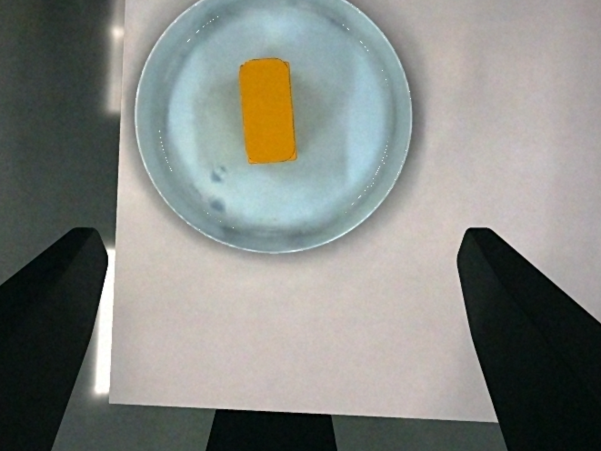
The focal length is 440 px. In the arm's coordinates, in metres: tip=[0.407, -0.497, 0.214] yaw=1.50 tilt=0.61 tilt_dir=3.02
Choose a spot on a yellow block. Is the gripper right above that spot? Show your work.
Yellow block: at (263, 137)
Spot straight below the gripper: (283, 171)
Error right in the image ≈ -0.011 m
Error up in the image ≈ 0.023 m
Image right, in the arm's axes = (cos(yaw), sin(yaw)) = (cos(1.50), sin(1.50)) = (0.071, 0.997)
Image up, in the arm's axes = (-sin(yaw), cos(yaw)) = (-0.997, 0.071)
Move = error right * image right + error up * image up = -0.011 * (0.071, 0.997) + 0.023 * (-0.997, 0.071) = (-0.024, -0.009) m
Goal = tip + move = (0.407, -0.497) + (-0.024, -0.009) = (0.383, -0.506) m
Length of the move = sqrt((-0.024)^2 + (-0.009)^2) = 0.026 m
Lined up (within 0.02 m)? 0.026 >= 0.02, so no
